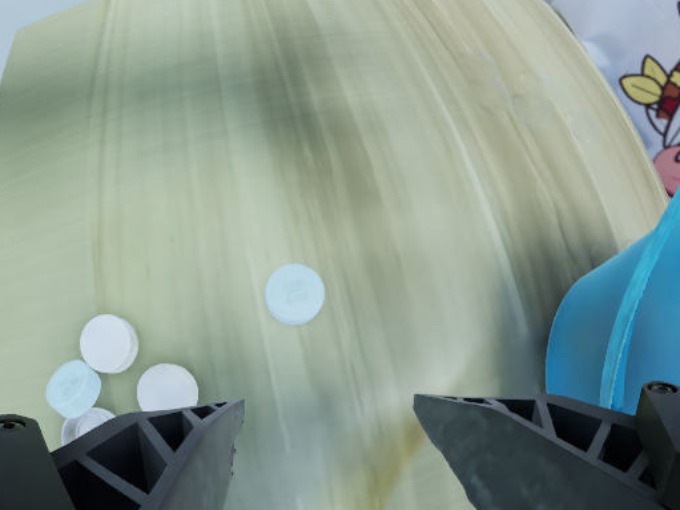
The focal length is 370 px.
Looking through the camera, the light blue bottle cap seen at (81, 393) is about 15 centimetres away.
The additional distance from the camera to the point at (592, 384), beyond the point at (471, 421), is 10 centimetres.
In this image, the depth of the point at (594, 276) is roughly 21 centimetres.
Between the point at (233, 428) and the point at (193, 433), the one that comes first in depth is the point at (193, 433).
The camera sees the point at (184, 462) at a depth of 4 centimetres.
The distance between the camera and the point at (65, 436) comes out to 15 centimetres.
